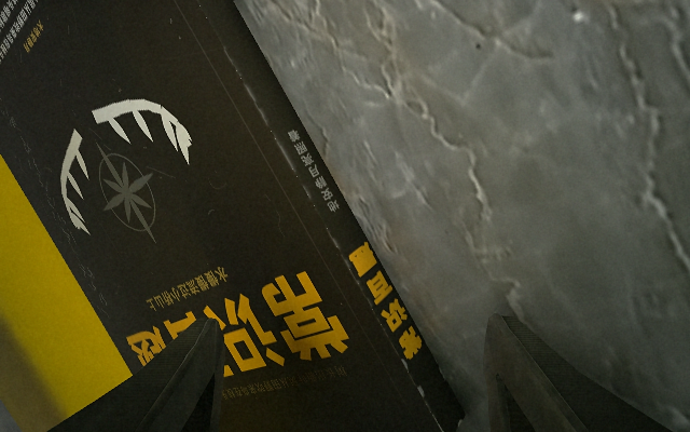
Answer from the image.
Input: What distance is there between the point at <380, 367> and the point at <141, 307>? In cm, please. Answer in a sentence.
Output: From the point at <380, 367> to the point at <141, 307> it is 10.7 cm.
Input: Estimate how far the point at <508, 224> lies from the point at <441, 110> in the physical scene. In cm, please. Answer in a sentence.
Output: The point at <441, 110> and the point at <508, 224> sit about 3.1 cm from each other.
Input: depth of the point at <141, 307>
In cm, please. Answer in a sentence.
Output: From the look of it, the point at <141, 307> is 23.5 cm from the camera.
Input: Looking at this photo, what's the depth of the point at <649, 321>? In cm, please. Answer in a sentence.
Output: The point at <649, 321> is at a depth of 13.5 cm.
